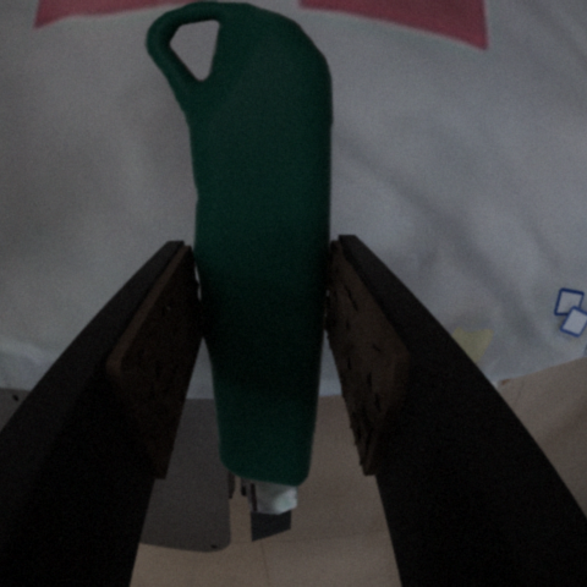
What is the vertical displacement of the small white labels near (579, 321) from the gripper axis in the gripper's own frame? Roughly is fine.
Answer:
5 centimetres down
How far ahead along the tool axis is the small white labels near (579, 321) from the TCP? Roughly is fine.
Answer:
5 centimetres
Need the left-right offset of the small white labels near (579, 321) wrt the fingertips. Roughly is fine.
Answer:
20 centimetres to the right
